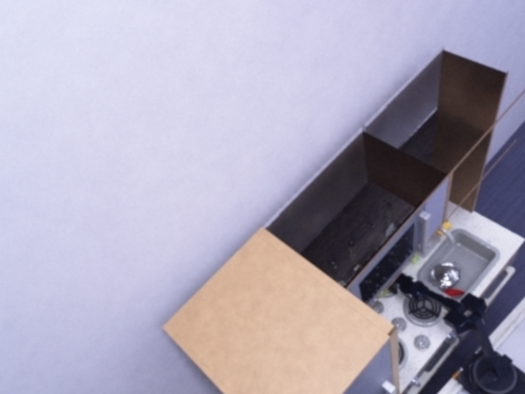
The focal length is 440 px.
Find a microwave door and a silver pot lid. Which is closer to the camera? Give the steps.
Microwave door: at (371, 276), depth ≈ 99.7 cm
Silver pot lid: at (444, 276), depth ≈ 158.2 cm
Comparison: 99.7 < 158.2
Closer to the camera: microwave door
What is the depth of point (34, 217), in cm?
69.2
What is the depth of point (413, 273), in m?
1.605
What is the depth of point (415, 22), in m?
1.162
